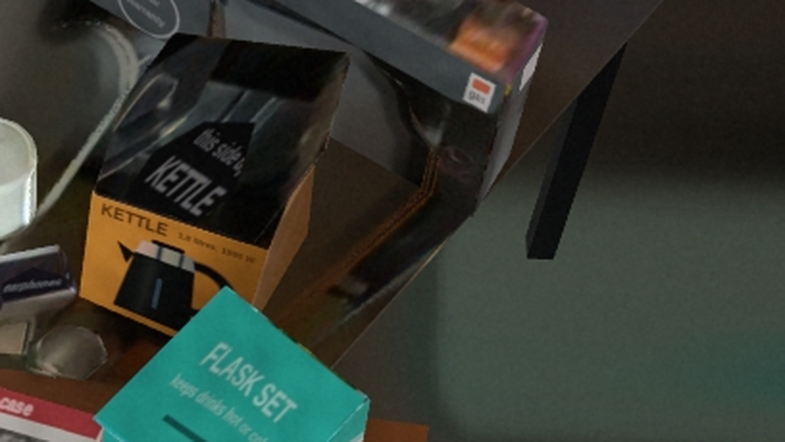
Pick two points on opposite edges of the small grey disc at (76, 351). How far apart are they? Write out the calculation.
True size ≈ 8.1 cm
Edge pixels: (27, 347), (107, 355)
Size in the image = √((107 - 27)² + (355 - 347)²) = 80 px
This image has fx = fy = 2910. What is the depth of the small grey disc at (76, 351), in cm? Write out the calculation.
Distance from the camera = focal length × true size / size in the image = 2910 × 8.1 / 80 = 294.6 cm
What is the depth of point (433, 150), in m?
2.957
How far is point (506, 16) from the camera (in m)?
2.822
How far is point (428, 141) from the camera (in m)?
2.949
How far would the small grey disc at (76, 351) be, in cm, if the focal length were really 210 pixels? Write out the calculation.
Distance from the camera = focal length × true size / size in the image = 210 × 8.1 / 80 = 21.3 cm
